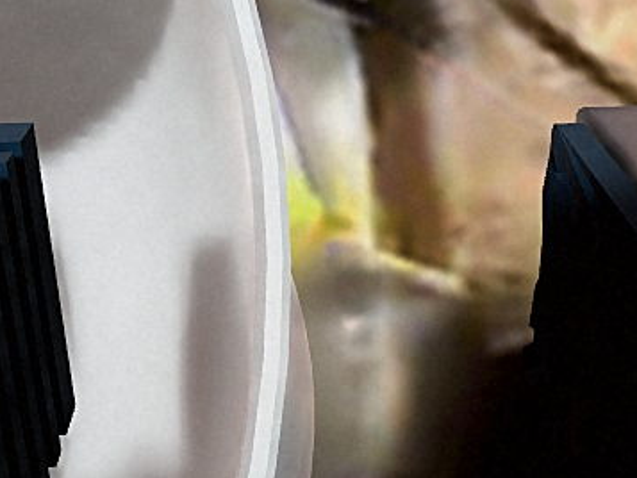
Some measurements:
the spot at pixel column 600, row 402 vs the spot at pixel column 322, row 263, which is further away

The spot at pixel column 322, row 263

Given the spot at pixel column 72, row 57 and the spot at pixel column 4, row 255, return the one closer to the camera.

The spot at pixel column 4, row 255

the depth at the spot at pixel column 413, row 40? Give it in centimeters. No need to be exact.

24 centimetres

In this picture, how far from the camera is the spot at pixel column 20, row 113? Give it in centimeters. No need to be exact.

18 centimetres

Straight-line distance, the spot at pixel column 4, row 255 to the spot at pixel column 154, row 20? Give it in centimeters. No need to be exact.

10 centimetres

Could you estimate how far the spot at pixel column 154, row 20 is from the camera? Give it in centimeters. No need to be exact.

15 centimetres

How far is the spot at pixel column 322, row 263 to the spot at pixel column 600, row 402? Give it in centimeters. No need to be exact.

18 centimetres

